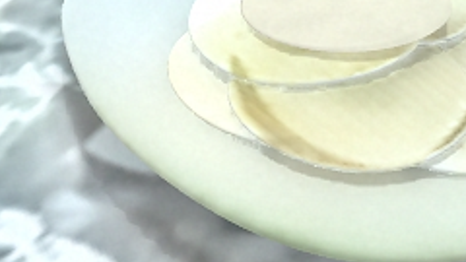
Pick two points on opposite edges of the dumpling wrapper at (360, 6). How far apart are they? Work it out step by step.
Physical size ≈ 7.2 cm
Edge pixels: (241, 6), (451, 6)
Size in pixels = 451 - 241 = 210 px
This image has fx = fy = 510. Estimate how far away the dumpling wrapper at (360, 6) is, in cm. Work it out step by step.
Depth = focal length · physical size / size in pixels = 510 · 7.2 / 210 = 17.5 cm
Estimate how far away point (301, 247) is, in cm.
11.3
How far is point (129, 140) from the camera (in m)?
0.132
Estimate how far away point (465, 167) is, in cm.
13.9
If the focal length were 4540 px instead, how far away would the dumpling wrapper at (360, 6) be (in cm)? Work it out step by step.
Depth = focal length · physical size / size in pixels = 4540 · 7.2 / 210 = 155.7 cm
